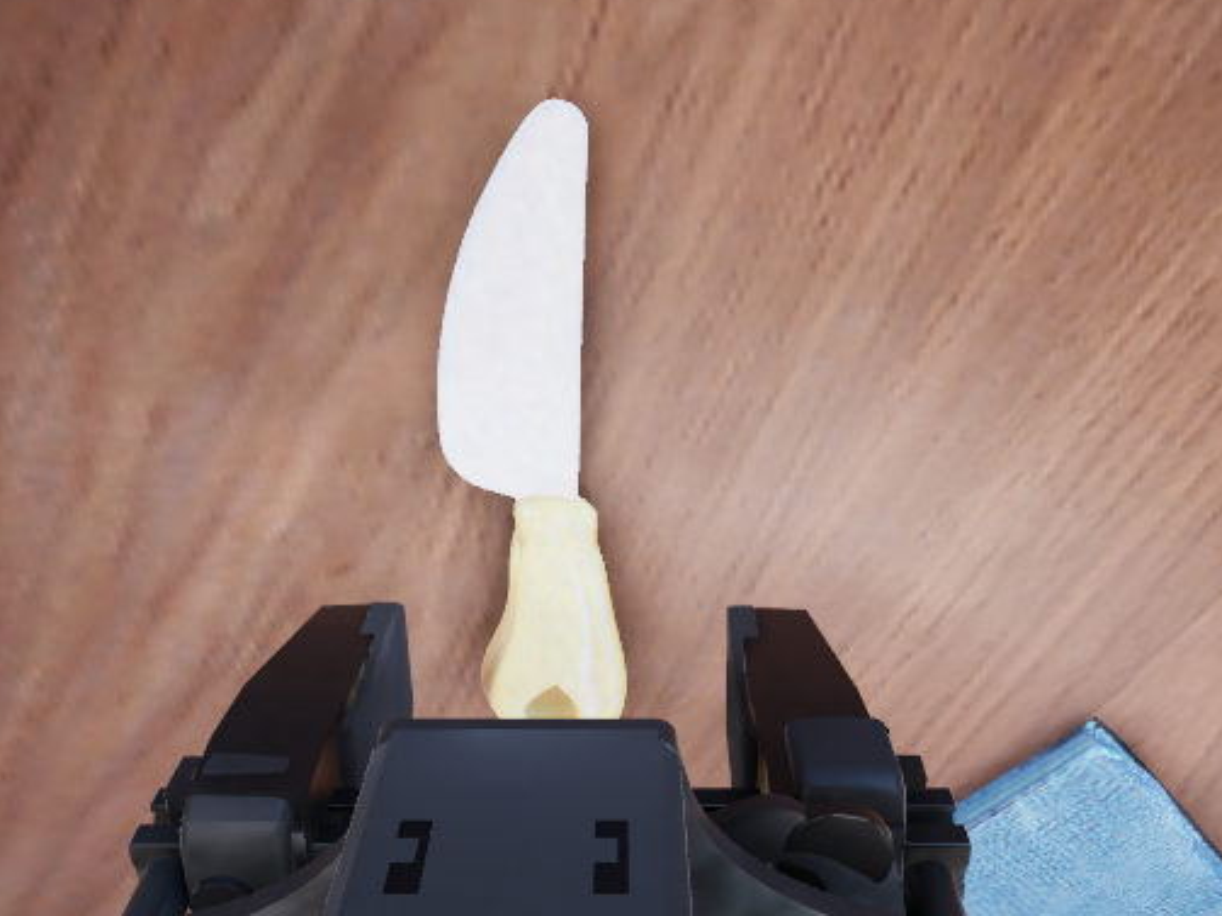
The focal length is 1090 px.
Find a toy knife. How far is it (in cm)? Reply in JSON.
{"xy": [528, 360], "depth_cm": 19.5}
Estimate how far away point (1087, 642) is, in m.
0.225
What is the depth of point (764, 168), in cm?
18.6
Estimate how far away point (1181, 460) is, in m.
0.209
